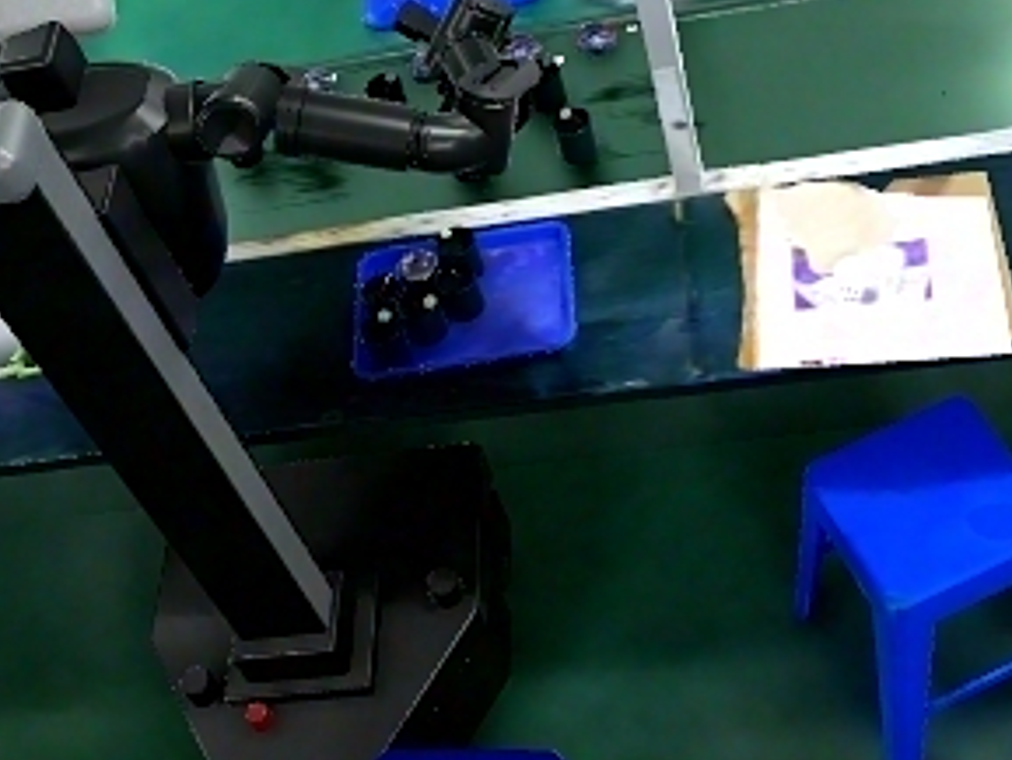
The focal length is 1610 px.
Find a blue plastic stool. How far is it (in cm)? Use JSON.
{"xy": [947, 520], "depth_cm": 233.5}
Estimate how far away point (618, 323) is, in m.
2.338
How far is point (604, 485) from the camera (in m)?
3.077
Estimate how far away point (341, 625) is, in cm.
258.0
